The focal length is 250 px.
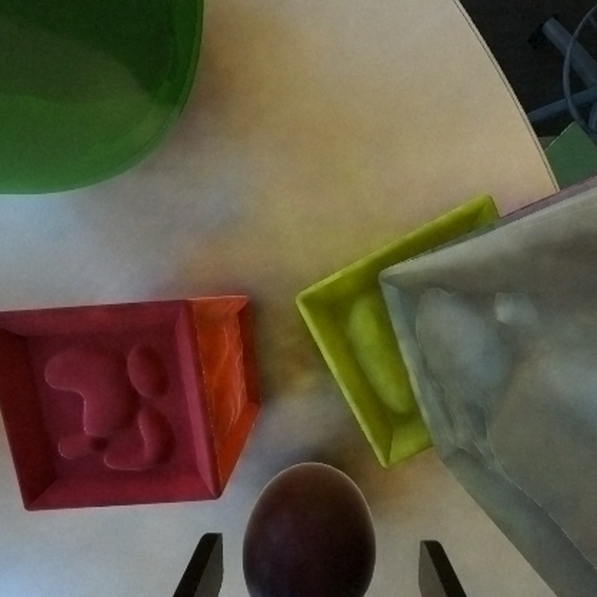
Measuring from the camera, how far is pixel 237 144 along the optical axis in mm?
121

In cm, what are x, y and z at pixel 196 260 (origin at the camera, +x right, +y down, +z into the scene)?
(-4.5, -1.5, 12.2)

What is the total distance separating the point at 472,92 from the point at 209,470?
0.576 ft

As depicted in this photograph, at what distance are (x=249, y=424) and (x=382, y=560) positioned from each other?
0.365ft

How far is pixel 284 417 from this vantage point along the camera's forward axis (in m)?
0.12

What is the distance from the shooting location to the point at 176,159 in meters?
0.12

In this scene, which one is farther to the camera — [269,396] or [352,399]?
[269,396]

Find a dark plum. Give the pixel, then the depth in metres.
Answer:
[312,550], 0.071 metres

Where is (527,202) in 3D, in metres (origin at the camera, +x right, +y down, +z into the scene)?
(0.107, -0.042, 0.110)

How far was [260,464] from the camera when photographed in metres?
0.12

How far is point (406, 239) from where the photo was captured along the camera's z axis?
6.1cm

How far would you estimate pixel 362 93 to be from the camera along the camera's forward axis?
0.12 m

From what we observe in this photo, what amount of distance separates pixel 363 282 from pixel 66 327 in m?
0.08

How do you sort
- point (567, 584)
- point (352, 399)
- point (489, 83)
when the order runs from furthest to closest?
point (489, 83), point (352, 399), point (567, 584)

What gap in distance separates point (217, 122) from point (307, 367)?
117mm

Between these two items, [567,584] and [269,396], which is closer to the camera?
[567,584]

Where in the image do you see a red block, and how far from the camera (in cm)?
(169, 390), 7.0 cm

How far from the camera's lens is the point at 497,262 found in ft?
0.07

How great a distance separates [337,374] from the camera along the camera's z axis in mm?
62
